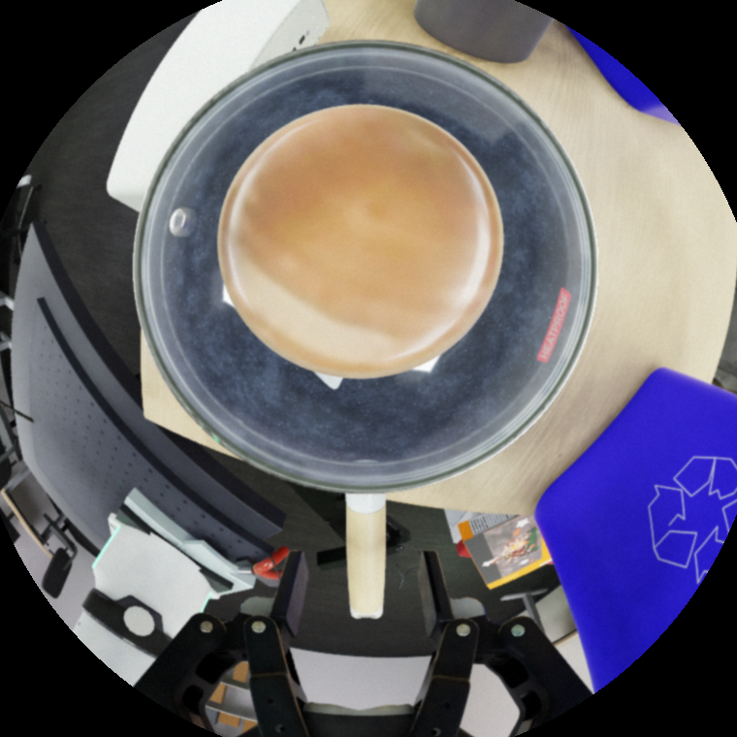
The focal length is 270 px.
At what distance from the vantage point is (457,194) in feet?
0.080

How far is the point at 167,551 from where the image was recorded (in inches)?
7.97

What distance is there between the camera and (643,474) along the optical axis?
0.128 m

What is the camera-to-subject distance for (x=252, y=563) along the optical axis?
24.0 cm

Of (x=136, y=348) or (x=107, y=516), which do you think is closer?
(x=107, y=516)

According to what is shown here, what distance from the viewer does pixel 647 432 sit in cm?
14.6

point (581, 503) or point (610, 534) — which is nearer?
point (610, 534)

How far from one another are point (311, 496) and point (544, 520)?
30.0cm

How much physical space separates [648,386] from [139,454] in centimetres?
51.2

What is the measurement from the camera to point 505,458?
201 millimetres

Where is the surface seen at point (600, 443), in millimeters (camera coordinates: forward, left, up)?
(188, -222, -72)

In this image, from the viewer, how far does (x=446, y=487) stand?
210 millimetres

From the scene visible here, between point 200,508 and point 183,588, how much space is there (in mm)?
122

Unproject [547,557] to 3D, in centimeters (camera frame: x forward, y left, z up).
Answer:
(51.2, -49.5, -52.2)

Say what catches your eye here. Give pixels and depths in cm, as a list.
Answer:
- glass pot lid (329, 354): 3.1 cm
- saucepan (359, 544): 11.9 cm

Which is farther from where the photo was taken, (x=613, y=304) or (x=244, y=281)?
(x=613, y=304)

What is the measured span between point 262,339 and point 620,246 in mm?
261

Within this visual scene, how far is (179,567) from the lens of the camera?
20.1 cm
